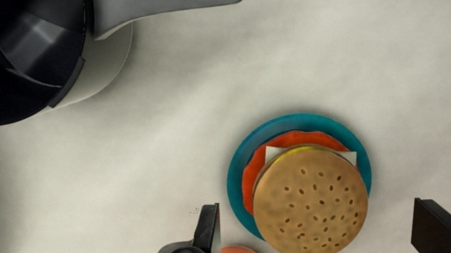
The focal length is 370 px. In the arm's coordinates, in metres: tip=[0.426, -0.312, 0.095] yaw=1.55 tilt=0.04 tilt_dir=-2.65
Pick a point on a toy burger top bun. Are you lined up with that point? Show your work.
Toy burger top bun: pixel (326, 196)
Spot straight below the gripper: (301, 185)
Offset right in the picture ≈ 0.013 m
Offset up in the picture ≈ -0.006 m
Picture right, in the arm's axes = (cos(yaw), sin(yaw)) = (cos(1.55), sin(1.55)) = (0.021, 1.000)
Picture up, in the arm's axes = (-sin(yaw), cos(yaw)) = (-1.000, 0.021)
Move = offset right × picture right + offset up × picture up = 0.013 × (0.021, 1.000) + (-0.006) × (-1.000, 0.021) = (0.006, 0.013) m
Goal = tip + move = (0.426, -0.312) + (0.006, 0.013) = (0.432, -0.299) m
Length of the move = √(0.006² + 0.013²) = 0.014 m
Lined up (within 0.02 m)? 0.014 < 0.02, so yes
